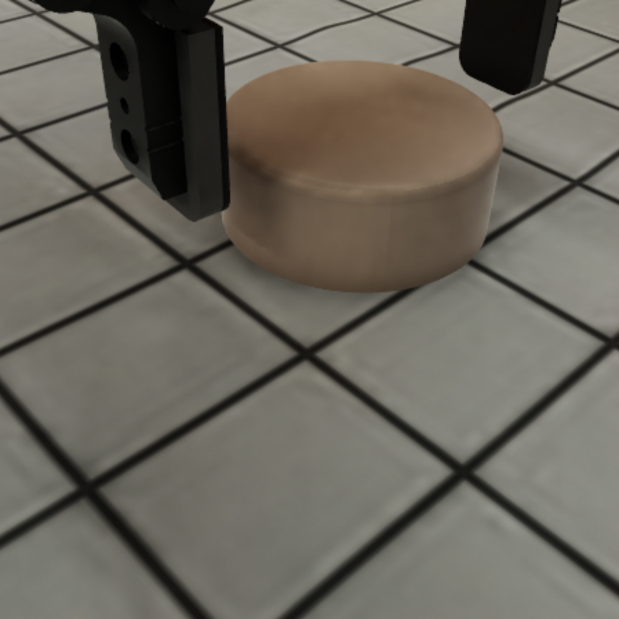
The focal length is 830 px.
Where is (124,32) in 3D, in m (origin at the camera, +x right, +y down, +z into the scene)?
(-0.029, -0.044, 0.129)

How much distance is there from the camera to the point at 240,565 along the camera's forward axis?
0.409ft

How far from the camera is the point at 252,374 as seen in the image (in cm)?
15.5

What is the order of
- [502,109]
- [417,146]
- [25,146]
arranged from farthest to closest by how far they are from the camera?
[502,109], [25,146], [417,146]

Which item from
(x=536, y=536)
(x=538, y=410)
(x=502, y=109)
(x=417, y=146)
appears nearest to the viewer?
(x=536, y=536)

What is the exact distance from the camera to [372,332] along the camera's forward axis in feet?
0.540

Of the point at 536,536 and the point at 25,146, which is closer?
the point at 536,536

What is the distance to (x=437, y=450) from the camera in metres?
0.142

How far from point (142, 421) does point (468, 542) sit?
58 millimetres

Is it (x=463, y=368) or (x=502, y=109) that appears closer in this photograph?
(x=463, y=368)

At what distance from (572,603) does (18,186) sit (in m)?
0.154

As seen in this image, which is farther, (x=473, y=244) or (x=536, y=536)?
(x=473, y=244)

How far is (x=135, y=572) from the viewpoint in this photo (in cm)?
12.3

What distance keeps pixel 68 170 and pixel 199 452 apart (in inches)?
3.93

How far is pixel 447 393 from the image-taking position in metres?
0.152

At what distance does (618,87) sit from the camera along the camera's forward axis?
0.838ft

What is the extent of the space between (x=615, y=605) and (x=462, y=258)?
80 mm

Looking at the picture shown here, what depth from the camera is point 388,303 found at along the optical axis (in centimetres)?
17.2

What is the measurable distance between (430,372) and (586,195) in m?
0.079

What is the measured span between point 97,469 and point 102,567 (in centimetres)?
1.8

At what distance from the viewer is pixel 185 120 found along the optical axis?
0.462 feet

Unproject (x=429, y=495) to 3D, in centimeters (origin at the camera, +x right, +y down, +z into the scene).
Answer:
(1.9, 3.0, 13.5)

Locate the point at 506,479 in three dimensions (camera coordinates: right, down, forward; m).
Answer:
(0.033, 0.028, 0.138)
